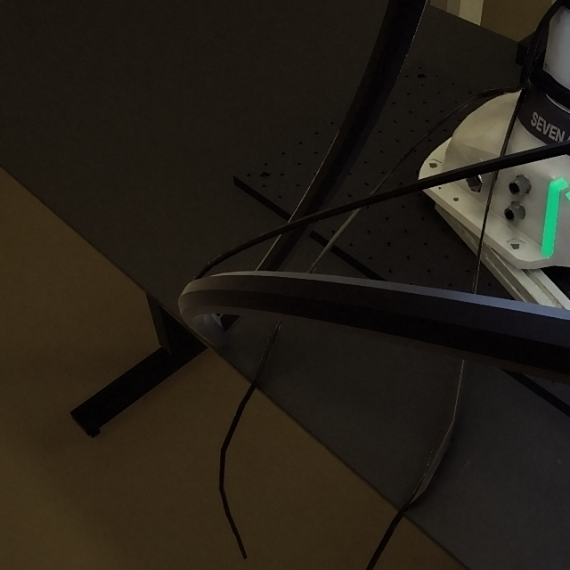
**The surface at 400,223 — depth, in inches?**
Estimated at 31.4 inches.

**Report the depth value at the surface at 427,245. Give it in inches.**
30.5 inches.

**I want to know how far the surface at 140,181 is from the camera. Give it in inches.**
34.7 inches.

**camera distance: the surface at 409,556 less than the surface at 394,82?**
nope

**The surface at 265,546 — depth, in inches?**
60.5 inches.

**Please tell me the depth of the surface at 52,183 as seen from the camera. Give it in inches.**
Its depth is about 35.0 inches.

**Distance of the surface at 409,556 relative to the surface at 265,546, in inches?**
Best guess: 10.7 inches.

**How far is the surface at 427,245 from the surface at 400,223, in inches?**
Roughly 1.5 inches in a straight line.

